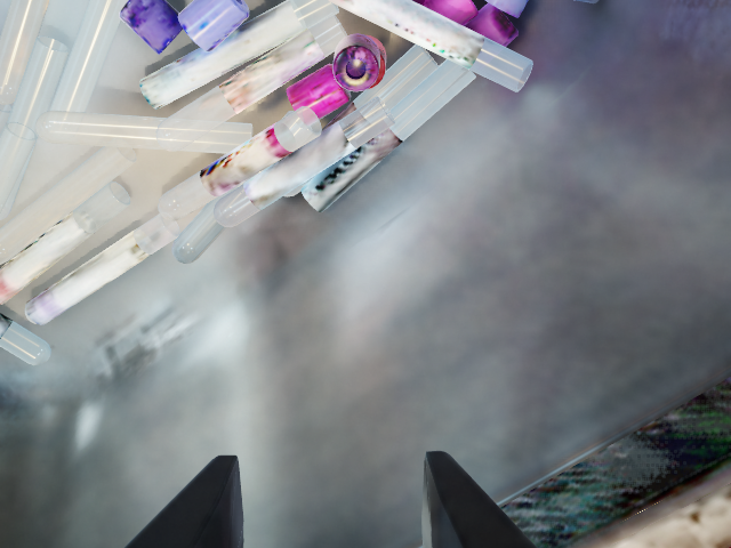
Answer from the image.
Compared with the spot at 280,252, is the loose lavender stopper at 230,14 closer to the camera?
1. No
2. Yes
2
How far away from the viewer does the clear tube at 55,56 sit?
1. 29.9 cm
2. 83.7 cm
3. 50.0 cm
1
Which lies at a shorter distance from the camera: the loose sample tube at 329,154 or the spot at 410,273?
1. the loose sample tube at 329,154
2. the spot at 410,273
2
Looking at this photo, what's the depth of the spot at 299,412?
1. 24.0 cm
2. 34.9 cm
1
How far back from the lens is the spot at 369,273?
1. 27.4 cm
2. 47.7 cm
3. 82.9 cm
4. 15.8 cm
1
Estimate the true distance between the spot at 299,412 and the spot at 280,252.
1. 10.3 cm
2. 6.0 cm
1
